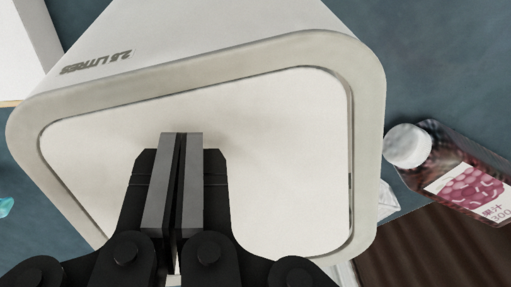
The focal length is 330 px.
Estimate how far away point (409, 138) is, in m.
0.290
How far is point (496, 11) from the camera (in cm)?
25.4
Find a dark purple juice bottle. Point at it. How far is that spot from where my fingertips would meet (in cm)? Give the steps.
Where the fingertips would meet: pixel (182, 167), depth ~ 10.7 cm
Dark purple juice bottle: pixel (493, 187), depth ~ 29.3 cm
Ahead = object depth - fingertip depth = 29.3 - 10.7 = 18.6 cm
Right of the fingertips ~ 26.3 cm
Down from the fingertips ~ 4.9 cm
Distance = sqrt(ahead**2 + right**2 + down**2) = sqrt(18.6**2 + 26.3**2 + 4.9**2) = 32.6 cm
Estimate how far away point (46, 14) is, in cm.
25.1
